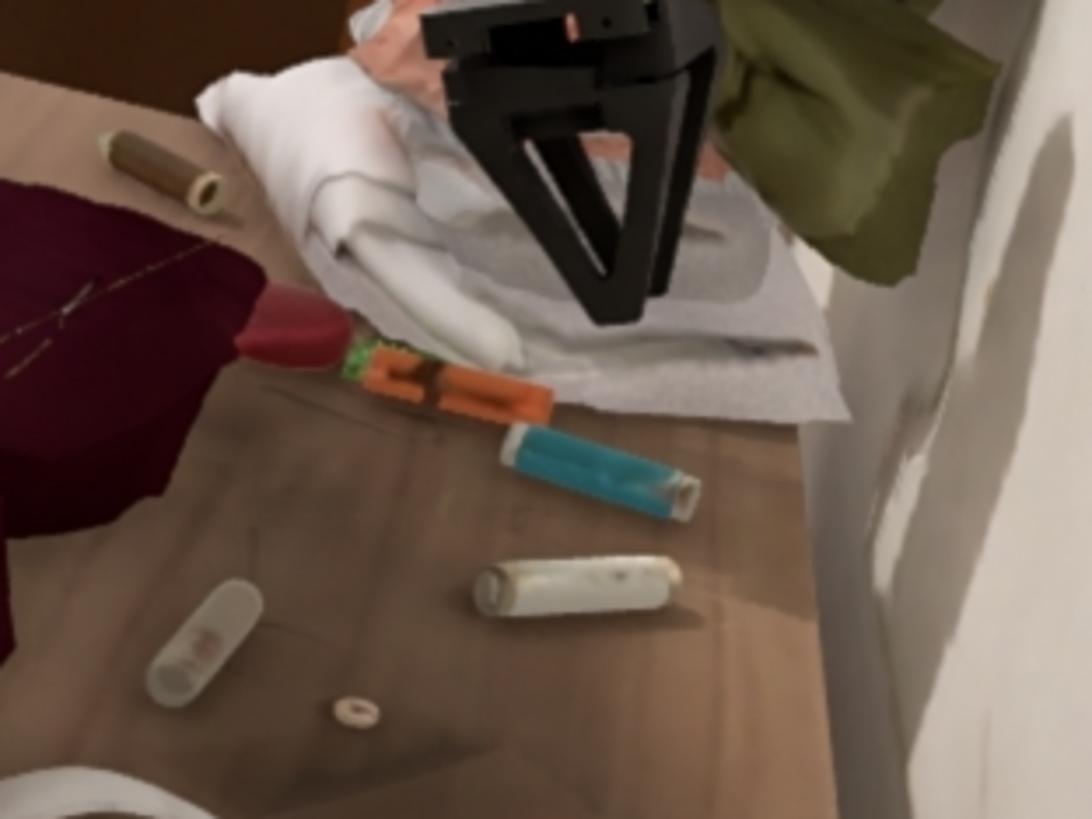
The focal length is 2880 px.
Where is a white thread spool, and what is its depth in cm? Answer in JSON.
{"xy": [519, 582], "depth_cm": 76.6}
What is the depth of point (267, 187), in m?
1.030
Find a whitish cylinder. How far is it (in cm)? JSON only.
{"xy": [236, 603], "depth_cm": 70.6}
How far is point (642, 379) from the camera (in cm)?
95.1
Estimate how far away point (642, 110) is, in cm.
80.8
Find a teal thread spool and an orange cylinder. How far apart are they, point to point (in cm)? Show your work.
Teal thread spool: at (652, 495), depth ≈ 86.5 cm
Orange cylinder: at (414, 376), depth ≈ 89.8 cm
Gap across the image ≈ 8.4 cm
Depth gap = 89.8 - 86.5 = 3.3 cm
Total distance = sqrt(gap across the image^2 + depth gap^2) = sqrt(8.4^2 + 3.3^2) = 9.0 cm
